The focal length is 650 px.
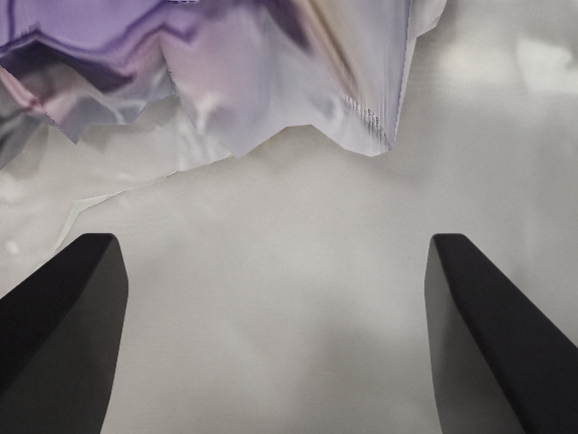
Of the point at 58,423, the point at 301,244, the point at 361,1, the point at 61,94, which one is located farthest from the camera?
the point at 301,244

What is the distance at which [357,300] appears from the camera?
0.607 feet

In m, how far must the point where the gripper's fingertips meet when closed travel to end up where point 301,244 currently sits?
0.096

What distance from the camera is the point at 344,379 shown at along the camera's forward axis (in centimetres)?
19.1

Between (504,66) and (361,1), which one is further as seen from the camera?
(504,66)

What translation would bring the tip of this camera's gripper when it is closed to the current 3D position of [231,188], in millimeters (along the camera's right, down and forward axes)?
(-14, -14, 94)

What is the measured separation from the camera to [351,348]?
188 millimetres

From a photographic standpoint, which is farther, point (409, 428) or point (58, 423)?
point (409, 428)

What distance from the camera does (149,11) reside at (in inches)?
5.87

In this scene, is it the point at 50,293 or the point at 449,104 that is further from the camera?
the point at 449,104

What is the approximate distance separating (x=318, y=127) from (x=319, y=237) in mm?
44

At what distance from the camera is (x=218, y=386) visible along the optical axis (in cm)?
19.4

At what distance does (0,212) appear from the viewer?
0.615 ft

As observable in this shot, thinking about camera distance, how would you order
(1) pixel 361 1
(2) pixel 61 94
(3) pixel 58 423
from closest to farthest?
1. (3) pixel 58 423
2. (1) pixel 361 1
3. (2) pixel 61 94

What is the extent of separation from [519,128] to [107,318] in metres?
0.128

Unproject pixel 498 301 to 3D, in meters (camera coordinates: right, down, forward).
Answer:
(0.022, 0.009, 0.067)

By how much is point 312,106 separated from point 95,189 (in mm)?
71

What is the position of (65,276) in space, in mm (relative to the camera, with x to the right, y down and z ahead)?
(-25, 7, 74)

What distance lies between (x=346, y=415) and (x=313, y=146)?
0.266 feet

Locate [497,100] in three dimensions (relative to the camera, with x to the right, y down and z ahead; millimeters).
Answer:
(55, -31, 169)

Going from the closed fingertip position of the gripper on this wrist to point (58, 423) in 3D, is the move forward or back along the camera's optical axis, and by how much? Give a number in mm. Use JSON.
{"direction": "back", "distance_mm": 18}

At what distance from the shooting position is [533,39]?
166 millimetres

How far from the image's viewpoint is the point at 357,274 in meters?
0.183

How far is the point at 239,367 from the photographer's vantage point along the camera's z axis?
0.631 ft

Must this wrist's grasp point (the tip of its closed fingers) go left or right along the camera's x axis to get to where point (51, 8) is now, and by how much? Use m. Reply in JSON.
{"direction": "left", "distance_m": 0.051}

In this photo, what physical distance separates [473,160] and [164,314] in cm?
9.9

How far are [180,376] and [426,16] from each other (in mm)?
123
